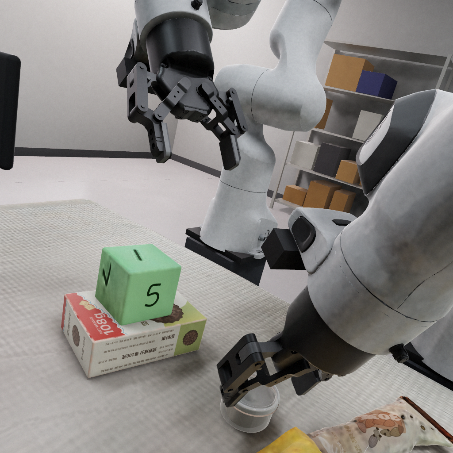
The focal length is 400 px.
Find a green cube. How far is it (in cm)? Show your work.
Location: (153, 286)
Edge pixels: (131, 323), (144, 244)
Span in pixels = √((144 - 131)² + (323 - 244)²) = 80 px
True span ≈ 10.1 cm
Depth = focal length × true span / span in pixels = 400 × 10.1 / 80 = 50.5 cm
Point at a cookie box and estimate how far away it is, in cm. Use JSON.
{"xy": [98, 356], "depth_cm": 42.8}
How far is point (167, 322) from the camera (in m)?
0.482
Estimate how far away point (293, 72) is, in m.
0.759
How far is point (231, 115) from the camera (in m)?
0.492
